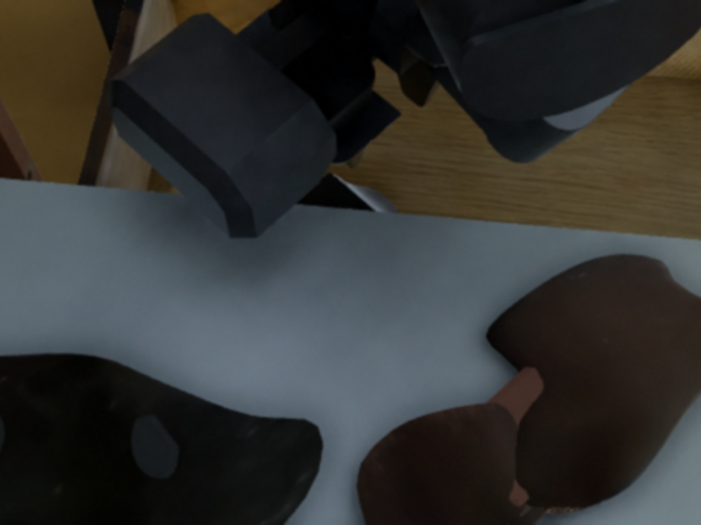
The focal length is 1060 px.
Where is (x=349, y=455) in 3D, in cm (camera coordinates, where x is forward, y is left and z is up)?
(31.7, 0.0, -5.8)

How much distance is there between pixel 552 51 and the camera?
0.674 ft

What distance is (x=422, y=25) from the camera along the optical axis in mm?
287

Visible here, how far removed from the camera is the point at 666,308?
33.3cm

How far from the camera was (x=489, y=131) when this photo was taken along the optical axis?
0.302m

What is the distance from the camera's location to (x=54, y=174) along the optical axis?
2.460ft

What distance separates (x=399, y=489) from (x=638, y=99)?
285 mm

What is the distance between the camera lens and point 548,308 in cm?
33.1

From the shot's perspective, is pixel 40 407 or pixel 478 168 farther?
pixel 478 168

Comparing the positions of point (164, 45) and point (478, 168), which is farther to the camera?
point (478, 168)

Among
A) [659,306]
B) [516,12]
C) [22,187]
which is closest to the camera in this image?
[516,12]

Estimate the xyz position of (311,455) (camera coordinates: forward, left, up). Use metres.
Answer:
(0.313, 0.011, -0.057)

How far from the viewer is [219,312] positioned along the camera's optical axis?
339 mm

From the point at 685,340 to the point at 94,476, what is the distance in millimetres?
183

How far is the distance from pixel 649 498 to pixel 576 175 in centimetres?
22.0

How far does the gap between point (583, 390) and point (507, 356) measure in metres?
0.025

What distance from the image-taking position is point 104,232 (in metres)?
0.352
